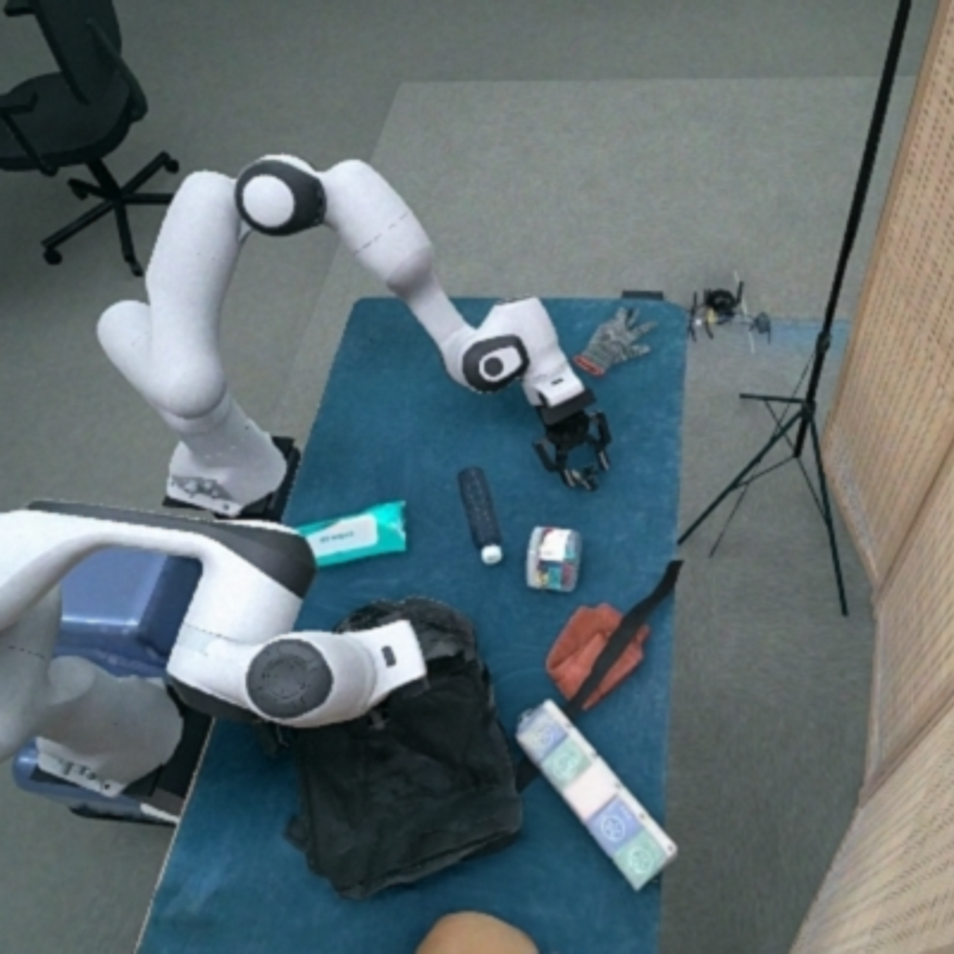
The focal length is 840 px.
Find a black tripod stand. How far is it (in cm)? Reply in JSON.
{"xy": [881, 103], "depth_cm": 140.1}
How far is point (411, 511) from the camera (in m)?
1.522
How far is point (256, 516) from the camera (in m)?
1.586
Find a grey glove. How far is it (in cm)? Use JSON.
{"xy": [604, 349], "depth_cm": 168.3}
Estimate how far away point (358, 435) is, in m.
1.626
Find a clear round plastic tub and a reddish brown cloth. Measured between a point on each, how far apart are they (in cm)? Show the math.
Clear round plastic tub: at (554, 571), depth ≈ 133.9 cm
Reddish brown cloth: at (590, 623), depth ≈ 137.0 cm
Offset in the image plane ≈ 10.6 cm
Depth offset = 137.0 - 133.9 = 3.1 cm
Straight-line distance = sqrt(offset in the image plane^2 + depth offset^2) = sqrt(10.6^2 + 3.1^2) = 11.0 cm
